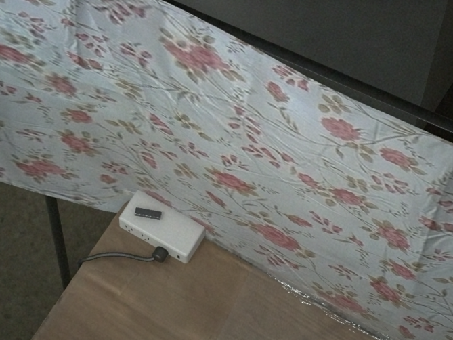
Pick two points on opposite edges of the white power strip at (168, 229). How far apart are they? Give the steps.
True size ≈ 14.2 cm
Edge pixels: (126, 206), (197, 246)
Size in the image = √((197 − 126)² + (246 − 206)²) = 81 px
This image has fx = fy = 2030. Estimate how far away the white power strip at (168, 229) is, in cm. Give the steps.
Distance = focal length × true size ÷ size in the image = 2030 × 14.2 ÷ 81 = 355.9 cm
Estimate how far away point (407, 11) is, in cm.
398.3
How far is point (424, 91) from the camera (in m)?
4.24
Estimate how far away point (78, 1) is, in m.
2.87
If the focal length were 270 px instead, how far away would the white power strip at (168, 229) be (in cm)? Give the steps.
Distance = focal length × true size ÷ size in the image = 270 × 14.2 ÷ 81 = 47.3 cm
